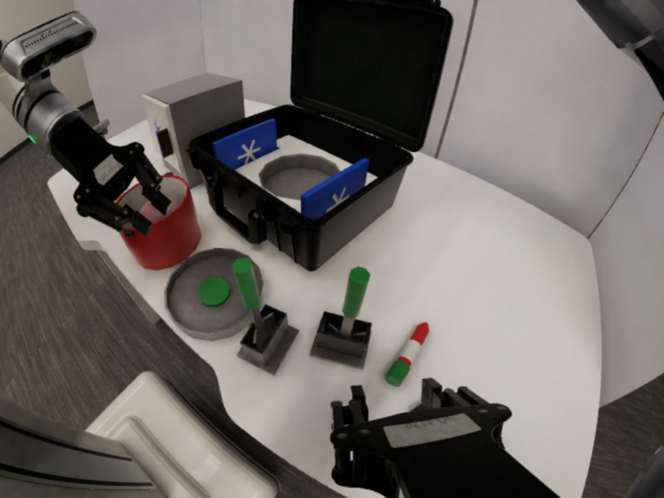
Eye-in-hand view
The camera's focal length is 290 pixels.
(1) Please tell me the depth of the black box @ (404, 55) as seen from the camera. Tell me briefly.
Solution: Maybe 34.3 cm.
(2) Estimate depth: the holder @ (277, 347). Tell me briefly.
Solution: Its depth is about 28.7 cm.
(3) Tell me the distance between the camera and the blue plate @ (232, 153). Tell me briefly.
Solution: Estimated at 41.9 cm.
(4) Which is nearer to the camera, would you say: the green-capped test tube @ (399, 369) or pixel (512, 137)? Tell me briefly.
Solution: the green-capped test tube @ (399, 369)
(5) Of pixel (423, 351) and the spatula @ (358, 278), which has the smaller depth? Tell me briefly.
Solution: The nearer one is the spatula @ (358, 278).
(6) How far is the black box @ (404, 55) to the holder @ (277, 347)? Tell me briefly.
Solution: Around 41.6 cm.
